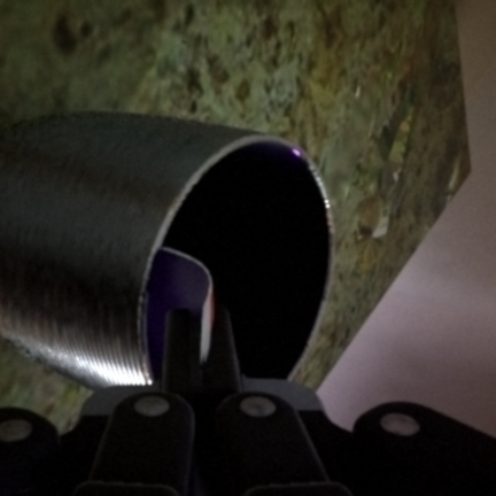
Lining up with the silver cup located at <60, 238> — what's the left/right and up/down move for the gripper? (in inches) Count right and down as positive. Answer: (-1.3, -0.6)
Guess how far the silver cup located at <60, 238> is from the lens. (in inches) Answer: 6.4
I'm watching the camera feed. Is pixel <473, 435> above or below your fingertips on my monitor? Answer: below
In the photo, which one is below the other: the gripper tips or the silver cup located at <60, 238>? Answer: the gripper tips
